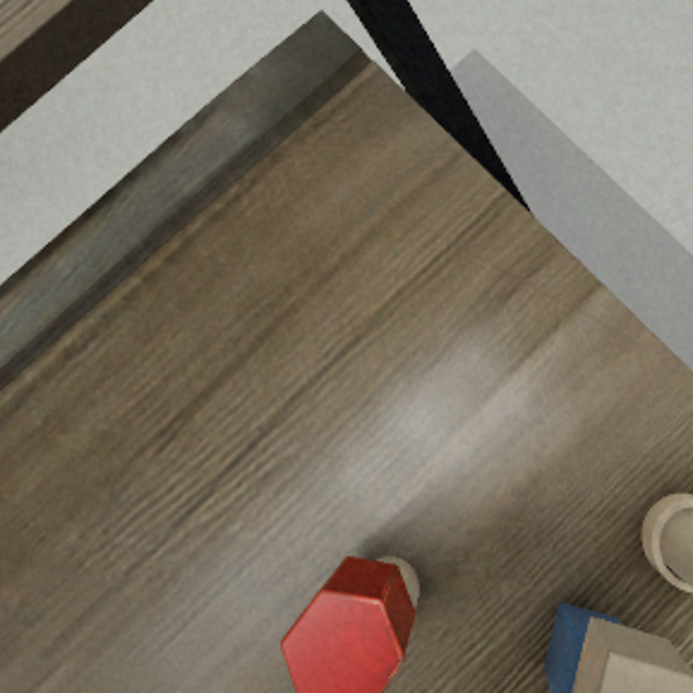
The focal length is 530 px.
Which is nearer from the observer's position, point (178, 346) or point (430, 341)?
point (430, 341)

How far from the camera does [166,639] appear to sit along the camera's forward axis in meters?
0.282

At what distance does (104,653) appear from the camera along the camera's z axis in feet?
0.948

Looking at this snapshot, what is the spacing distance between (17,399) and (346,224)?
18.4cm

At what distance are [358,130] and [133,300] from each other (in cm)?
14.5

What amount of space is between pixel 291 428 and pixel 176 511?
0.220 ft

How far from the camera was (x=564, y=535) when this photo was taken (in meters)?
0.238

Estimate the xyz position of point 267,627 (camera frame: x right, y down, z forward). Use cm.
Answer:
(-2.9, 13.0, 27.1)

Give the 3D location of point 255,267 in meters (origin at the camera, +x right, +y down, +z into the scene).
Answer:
(-0.039, -0.042, 0.288)

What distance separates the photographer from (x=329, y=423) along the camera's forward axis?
0.891ft

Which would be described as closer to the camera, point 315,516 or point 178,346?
point 315,516

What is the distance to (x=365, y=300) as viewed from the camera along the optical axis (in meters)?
0.272

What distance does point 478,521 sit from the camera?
24.9 cm

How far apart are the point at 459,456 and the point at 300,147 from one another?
180mm

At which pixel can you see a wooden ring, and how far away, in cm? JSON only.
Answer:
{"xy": [653, 528], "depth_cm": 21.5}

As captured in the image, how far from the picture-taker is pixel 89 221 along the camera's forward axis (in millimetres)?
312

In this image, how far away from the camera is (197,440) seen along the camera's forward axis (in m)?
0.287

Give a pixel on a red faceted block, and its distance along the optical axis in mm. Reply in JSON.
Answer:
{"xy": [324, 653], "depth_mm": 193}

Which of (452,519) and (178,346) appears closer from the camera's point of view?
(452,519)
